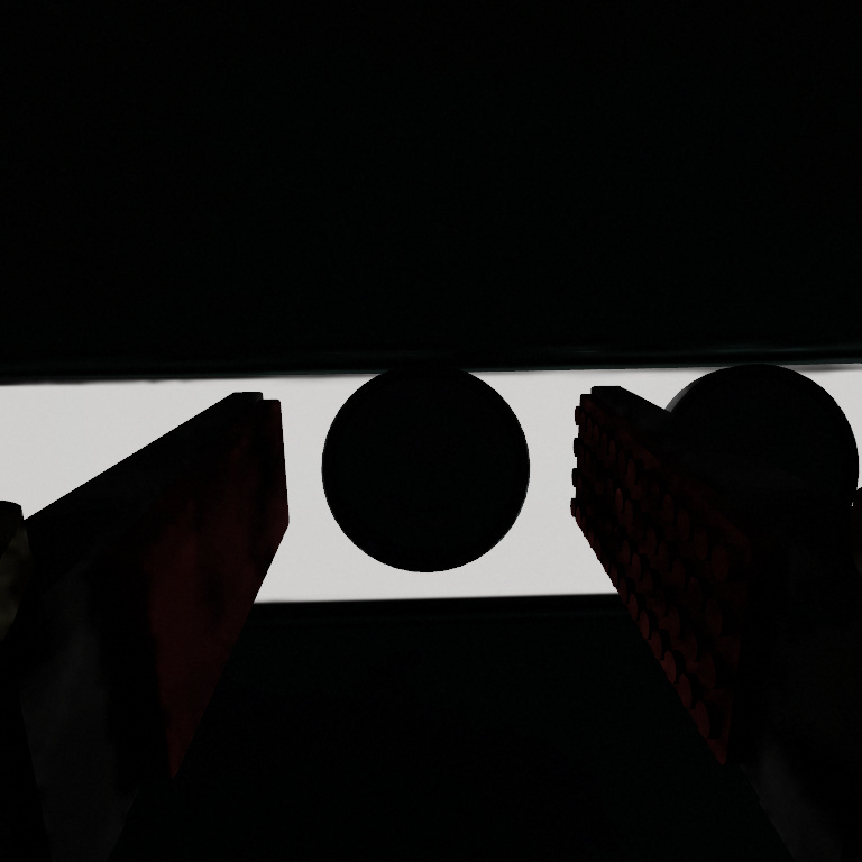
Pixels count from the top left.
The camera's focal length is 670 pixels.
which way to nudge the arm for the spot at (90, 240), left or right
Left, judging by the image.
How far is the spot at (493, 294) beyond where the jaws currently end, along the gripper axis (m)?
The spot at (493, 294) is 0.027 metres ahead.
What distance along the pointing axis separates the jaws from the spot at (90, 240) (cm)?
That'd be 3.0 centimetres.
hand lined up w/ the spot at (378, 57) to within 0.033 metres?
No.
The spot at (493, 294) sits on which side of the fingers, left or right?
The answer is right.
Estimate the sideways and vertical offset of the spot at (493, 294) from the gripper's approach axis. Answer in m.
Shift 0.013 metres right and 0.025 metres up.
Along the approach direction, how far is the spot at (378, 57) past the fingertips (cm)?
3.9 centimetres along the approach axis.
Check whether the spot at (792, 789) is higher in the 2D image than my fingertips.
No.
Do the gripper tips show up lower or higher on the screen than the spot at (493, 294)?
The gripper tips are lower in the 2D image.
